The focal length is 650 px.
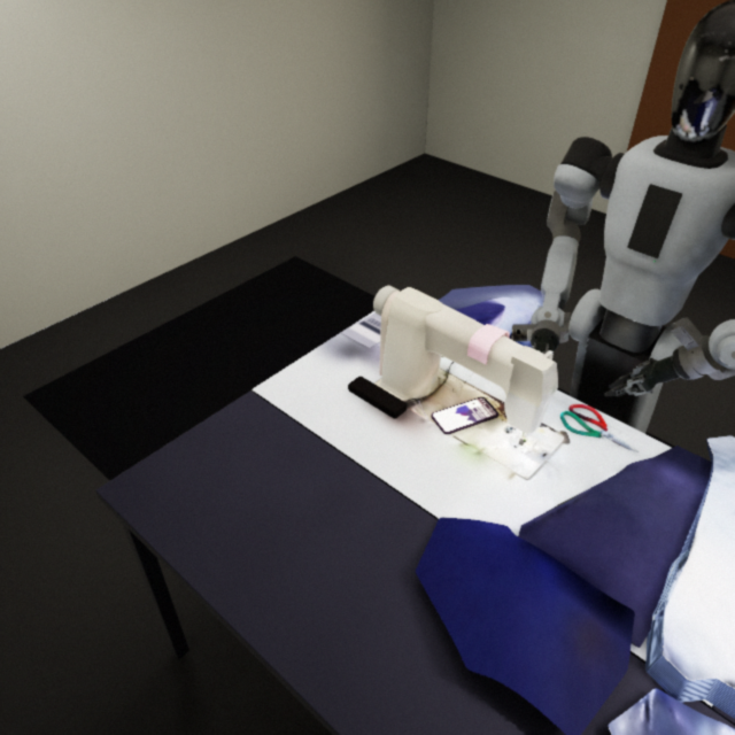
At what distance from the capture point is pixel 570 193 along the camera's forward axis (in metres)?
1.520

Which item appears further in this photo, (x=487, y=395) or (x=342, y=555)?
(x=487, y=395)

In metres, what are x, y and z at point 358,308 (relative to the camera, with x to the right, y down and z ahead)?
(-0.044, -0.301, 3.293)

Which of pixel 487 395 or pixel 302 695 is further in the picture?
pixel 487 395

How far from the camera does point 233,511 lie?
4.600 ft

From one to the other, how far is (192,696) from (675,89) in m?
1.916

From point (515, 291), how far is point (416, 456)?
28.87 inches

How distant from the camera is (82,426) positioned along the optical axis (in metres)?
2.637

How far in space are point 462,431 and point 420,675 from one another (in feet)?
2.014

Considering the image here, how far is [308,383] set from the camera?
67.98 inches

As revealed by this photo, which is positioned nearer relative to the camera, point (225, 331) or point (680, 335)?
point (680, 335)

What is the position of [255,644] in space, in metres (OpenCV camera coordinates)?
(-0.203, 0.503, 1.174)

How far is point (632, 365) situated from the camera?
5.288ft

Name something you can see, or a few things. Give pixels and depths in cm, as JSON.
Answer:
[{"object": "smartphone", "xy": [449, 423], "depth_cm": 160.0}, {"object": "cream sewing machine", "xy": [520, 366], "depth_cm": 140.5}, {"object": "black rectangular block", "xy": [366, 394], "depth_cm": 165.6}, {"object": "scissors", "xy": [603, 425], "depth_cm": 159.3}]

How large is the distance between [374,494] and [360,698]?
44.1cm

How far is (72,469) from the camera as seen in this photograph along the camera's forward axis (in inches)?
97.11

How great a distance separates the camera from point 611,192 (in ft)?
4.741

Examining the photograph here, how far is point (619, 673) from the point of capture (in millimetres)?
1090
